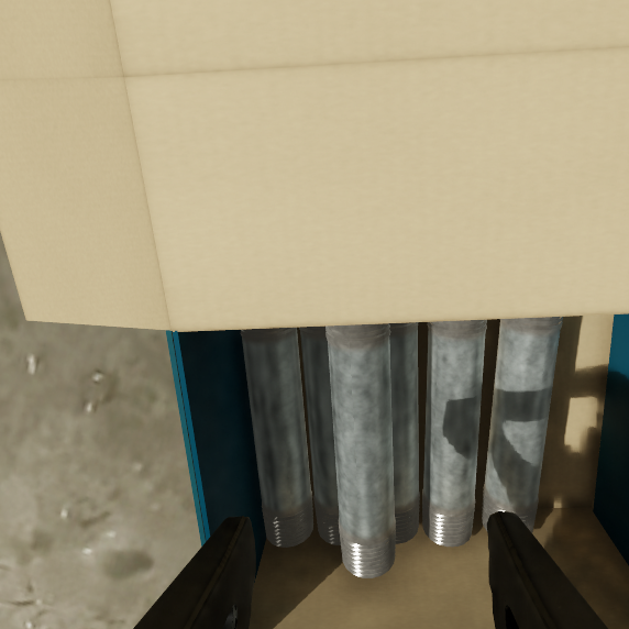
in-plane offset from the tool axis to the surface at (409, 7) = 0.6 centimetres to the right and 9.8 centimetres up.
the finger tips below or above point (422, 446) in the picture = Below.
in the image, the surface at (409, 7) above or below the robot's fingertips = Above.
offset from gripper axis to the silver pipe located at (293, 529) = 2.7 centimetres to the left and 6.7 centimetres down.
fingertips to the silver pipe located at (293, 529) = 8.8 centimetres.
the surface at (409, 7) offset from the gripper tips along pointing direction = 3.3 centimetres.
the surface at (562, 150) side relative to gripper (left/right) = Right.
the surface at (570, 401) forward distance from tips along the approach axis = 7.8 centimetres.
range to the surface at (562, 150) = 9.2 centimetres.
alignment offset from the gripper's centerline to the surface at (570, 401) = 7.8 centimetres to the right and 2.7 centimetres down.
